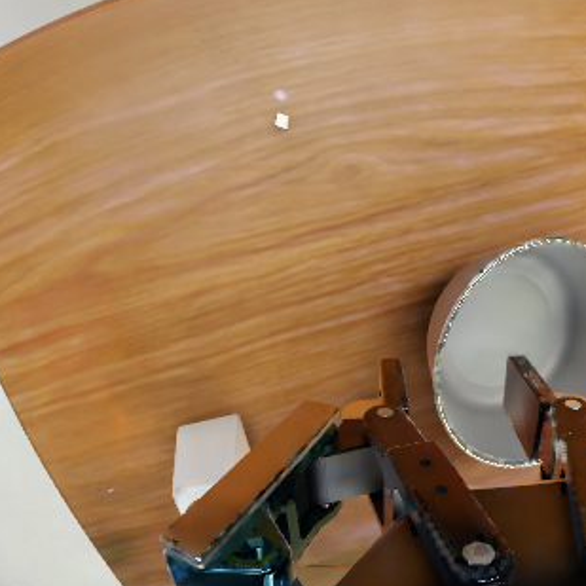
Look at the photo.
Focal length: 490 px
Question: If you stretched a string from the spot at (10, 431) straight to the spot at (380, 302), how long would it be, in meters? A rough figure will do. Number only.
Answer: 1.14

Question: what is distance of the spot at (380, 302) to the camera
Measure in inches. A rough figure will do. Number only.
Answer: 10

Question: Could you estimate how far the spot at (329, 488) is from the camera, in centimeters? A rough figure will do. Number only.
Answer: 12

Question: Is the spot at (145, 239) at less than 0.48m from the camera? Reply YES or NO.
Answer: YES

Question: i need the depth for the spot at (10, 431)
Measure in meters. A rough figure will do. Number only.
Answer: 1.03

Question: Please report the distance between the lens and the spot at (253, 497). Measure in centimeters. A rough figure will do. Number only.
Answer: 9

